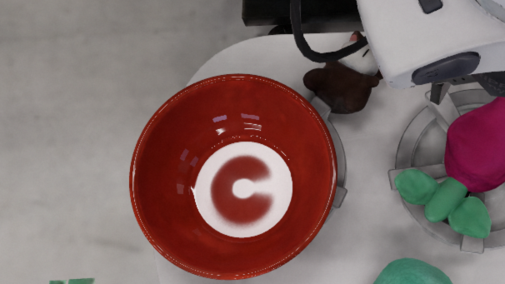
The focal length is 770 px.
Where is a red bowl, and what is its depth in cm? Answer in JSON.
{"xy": [245, 164], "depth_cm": 63.2}
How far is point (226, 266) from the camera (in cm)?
58.5
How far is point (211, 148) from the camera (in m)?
0.64
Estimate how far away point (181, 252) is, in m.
0.59
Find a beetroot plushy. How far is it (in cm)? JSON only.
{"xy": [496, 150], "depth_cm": 56.5}
